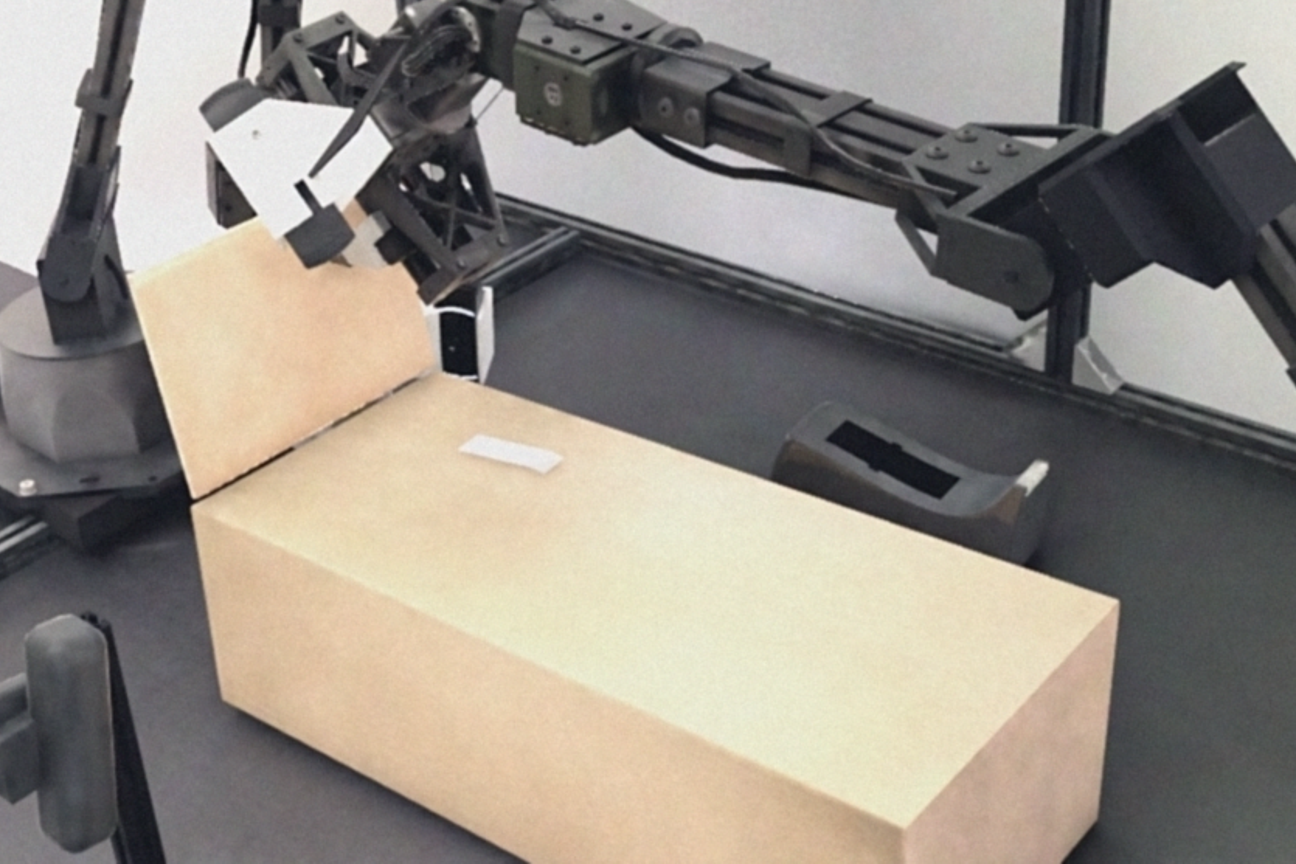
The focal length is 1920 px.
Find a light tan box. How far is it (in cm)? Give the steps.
Pixel: (559, 630)
Endpoints: (192, 517), (1093, 822)
Size in pixels = √((1093 - 192)² + (822 - 517)²) = 951 px
Physical size ≈ 45.7 cm
Depth = focal length · physical size / size in pixels = 1920 · 45.7 / 951 = 92.3 cm
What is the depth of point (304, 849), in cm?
94.1
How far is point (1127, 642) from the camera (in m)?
1.03
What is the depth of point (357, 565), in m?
0.92
